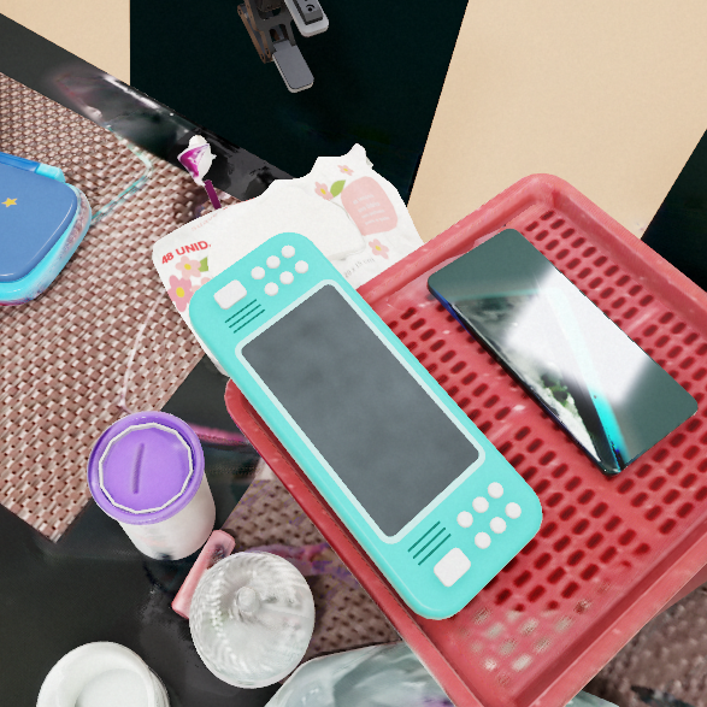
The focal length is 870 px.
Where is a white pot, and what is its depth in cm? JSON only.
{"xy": [123, 701], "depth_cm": 52.8}
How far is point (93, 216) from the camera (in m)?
0.723
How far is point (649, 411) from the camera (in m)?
0.497
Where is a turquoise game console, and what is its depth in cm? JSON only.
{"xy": [459, 512], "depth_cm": 44.2}
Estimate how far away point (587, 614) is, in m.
0.441
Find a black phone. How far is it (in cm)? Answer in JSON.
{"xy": [514, 325], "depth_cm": 52.7}
